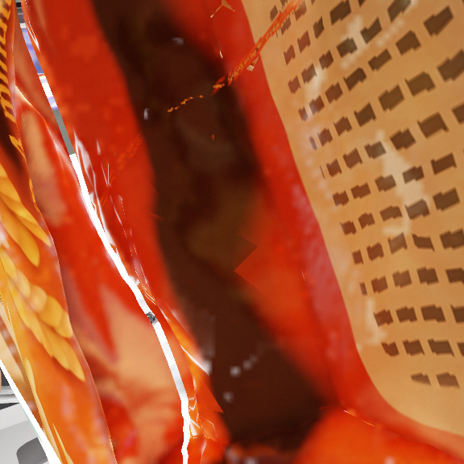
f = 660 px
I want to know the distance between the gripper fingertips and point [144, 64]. 47 millimetres
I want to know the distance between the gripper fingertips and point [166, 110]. 37 millimetres
